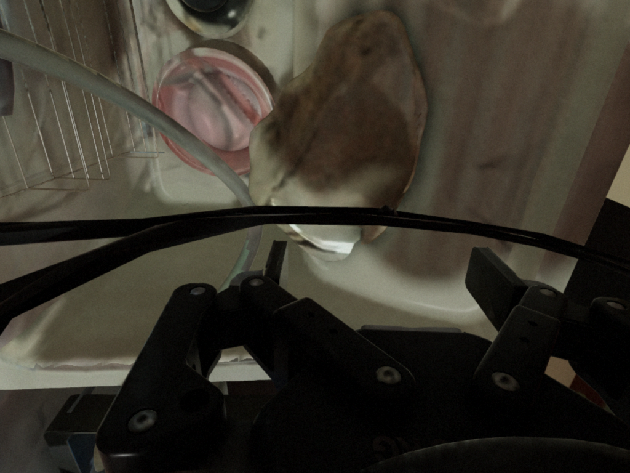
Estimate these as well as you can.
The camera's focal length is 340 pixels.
(1) Tell me the distance from the viewpoint to the rag @ <355, 143>. [millimetres] Format: JSON
Solution: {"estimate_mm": 260}
(2) Please report the distance between the lens and point <440, 85>. [millimetres] Format: JSON
Solution: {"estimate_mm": 252}
(3) Along the viewing direction, how far away is the grey hose @ <76, 70> in millimetres? Format: JSON
Solution: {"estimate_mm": 212}
